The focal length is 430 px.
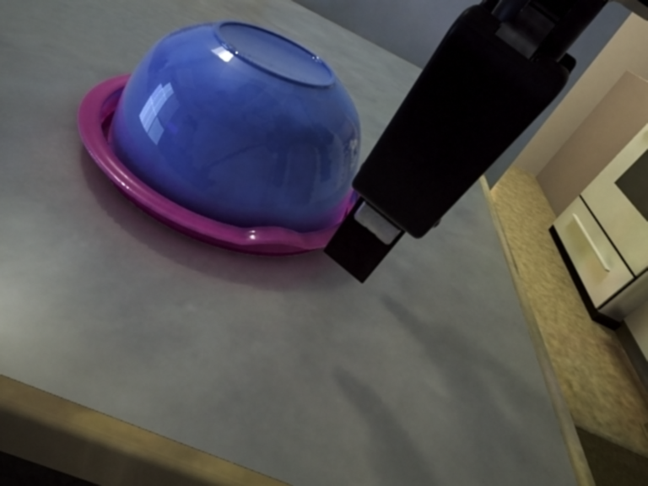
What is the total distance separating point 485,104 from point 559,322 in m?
2.051

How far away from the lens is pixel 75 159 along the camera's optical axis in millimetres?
220

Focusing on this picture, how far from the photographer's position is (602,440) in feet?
4.625

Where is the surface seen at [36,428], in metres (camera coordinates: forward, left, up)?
(0.132, 0.088, -0.057)

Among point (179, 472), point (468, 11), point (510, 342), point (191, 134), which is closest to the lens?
point (468, 11)

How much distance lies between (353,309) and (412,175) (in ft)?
0.389

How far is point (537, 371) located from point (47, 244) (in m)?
0.259

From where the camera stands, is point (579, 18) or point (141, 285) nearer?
point (579, 18)

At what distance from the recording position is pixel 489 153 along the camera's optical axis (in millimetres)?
104

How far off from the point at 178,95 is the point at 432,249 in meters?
0.192

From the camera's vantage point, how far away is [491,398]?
0.217 metres

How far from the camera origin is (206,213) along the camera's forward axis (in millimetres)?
210

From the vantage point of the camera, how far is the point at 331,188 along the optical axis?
0.755 ft

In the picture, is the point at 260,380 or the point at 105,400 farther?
the point at 260,380

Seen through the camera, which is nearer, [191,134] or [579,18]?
[579,18]

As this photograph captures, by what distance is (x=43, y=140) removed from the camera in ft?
0.724

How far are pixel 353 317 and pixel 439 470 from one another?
77mm

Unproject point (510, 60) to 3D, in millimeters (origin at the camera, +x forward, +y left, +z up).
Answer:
(91, -39, 39)

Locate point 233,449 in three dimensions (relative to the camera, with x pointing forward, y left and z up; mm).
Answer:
(147, 31, -70)

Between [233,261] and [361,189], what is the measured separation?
104 millimetres

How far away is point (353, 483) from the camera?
155 mm

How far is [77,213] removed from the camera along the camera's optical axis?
19.4 centimetres

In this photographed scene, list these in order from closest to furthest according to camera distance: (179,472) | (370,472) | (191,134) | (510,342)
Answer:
(179,472) → (370,472) → (191,134) → (510,342)
